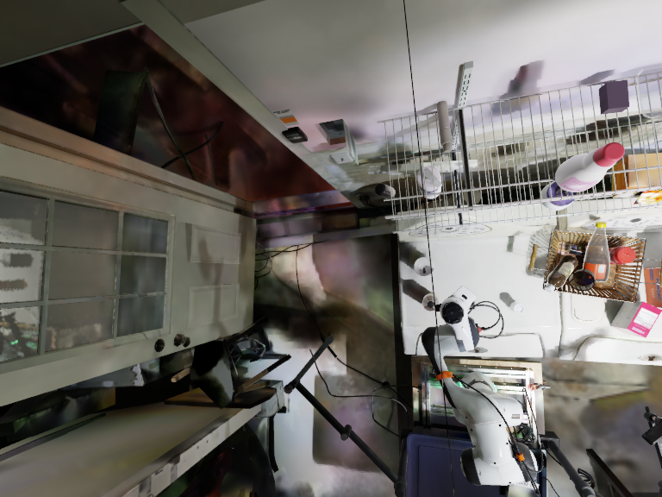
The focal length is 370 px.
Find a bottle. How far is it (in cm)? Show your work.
Location: (601, 253)
Opposite edges: (596, 227), (596, 281)
Span in the image = 281 - 227 = 54 px
True span ≈ 22.5 cm
Distance from the camera = focal length * true span / span in the image = 370 * 22.5 / 54 = 154.2 cm
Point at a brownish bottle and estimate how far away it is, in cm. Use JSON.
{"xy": [559, 279], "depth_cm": 149.4}
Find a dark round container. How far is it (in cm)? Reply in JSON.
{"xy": [582, 282], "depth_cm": 154.2}
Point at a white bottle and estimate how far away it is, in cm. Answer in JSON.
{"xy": [576, 171], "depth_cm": 90.7}
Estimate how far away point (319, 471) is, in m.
2.747
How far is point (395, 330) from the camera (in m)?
2.668
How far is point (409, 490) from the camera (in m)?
1.719
